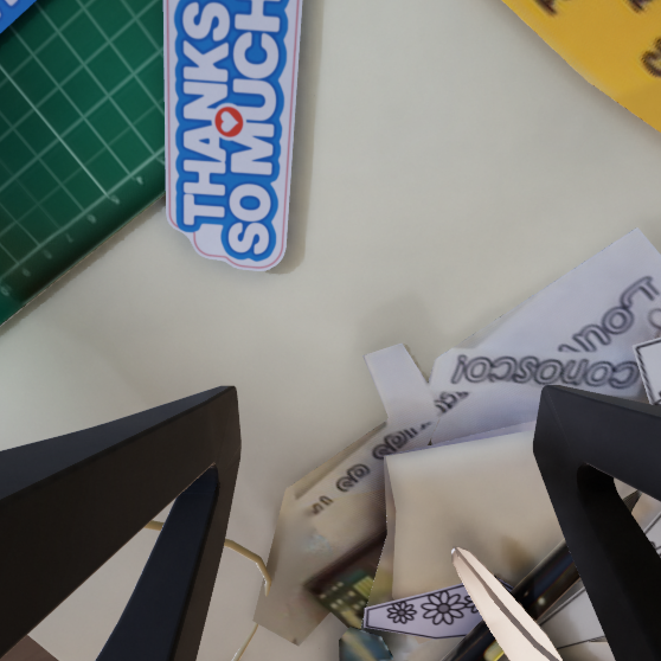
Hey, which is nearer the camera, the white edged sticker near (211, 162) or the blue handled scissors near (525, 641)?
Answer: The white edged sticker
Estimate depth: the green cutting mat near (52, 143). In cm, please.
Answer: 13.2 cm
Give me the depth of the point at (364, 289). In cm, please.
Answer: 14.8 cm
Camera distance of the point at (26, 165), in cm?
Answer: 13.5 cm
